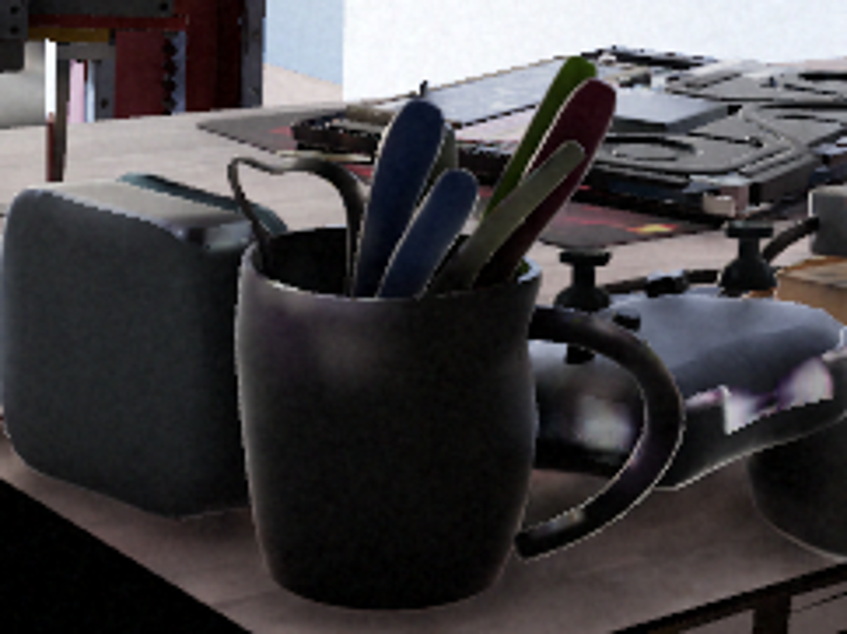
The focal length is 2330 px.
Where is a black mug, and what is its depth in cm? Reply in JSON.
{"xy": [348, 457], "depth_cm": 60.2}
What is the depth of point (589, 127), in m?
0.618
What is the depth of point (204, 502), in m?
0.664
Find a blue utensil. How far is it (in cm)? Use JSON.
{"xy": [439, 232], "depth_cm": 58.6}
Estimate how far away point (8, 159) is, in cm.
113.9
